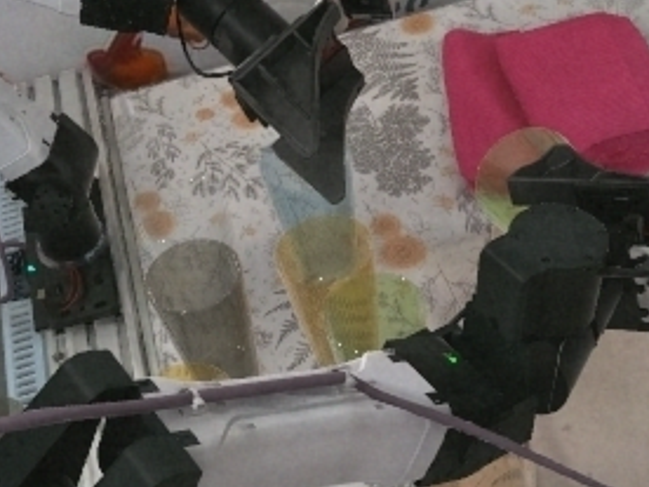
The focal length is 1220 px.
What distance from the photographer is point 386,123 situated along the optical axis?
1.340m

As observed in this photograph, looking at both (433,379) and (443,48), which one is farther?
(443,48)

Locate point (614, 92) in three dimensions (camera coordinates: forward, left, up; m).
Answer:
(1.262, -0.302, 0.156)

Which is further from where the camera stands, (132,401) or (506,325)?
(506,325)

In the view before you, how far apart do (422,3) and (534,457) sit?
38.91 inches

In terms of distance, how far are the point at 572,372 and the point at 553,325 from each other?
47mm

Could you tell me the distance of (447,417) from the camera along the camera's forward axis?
2.155 ft

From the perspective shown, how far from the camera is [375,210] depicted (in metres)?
1.252

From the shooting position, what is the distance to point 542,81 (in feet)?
4.247

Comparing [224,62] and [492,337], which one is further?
[224,62]

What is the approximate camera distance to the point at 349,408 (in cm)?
63.5

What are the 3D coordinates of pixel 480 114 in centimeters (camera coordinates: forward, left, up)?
(128.2, -16.5, 13.6)

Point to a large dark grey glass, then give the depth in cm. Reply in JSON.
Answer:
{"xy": [215, 323], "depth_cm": 102.5}

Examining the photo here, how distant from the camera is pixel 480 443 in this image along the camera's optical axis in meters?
0.692

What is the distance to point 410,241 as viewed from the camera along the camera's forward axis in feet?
3.988

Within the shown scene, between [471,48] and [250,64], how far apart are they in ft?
1.630

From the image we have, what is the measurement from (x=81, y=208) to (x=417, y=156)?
0.359m

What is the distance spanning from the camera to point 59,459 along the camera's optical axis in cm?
60.4
